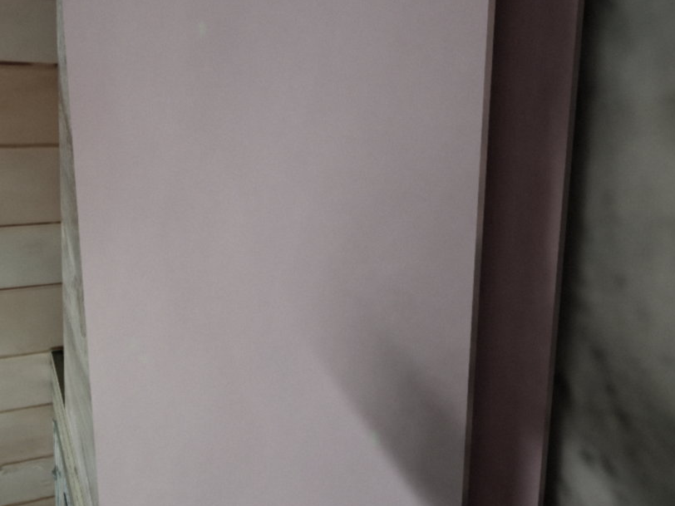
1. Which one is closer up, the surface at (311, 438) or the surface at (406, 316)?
The surface at (406, 316)
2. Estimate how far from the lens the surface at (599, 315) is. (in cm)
8 cm
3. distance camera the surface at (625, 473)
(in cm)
8 cm
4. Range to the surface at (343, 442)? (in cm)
11 cm
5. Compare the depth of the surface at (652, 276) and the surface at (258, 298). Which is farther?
The surface at (258, 298)
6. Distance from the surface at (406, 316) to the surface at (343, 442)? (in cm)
3 cm
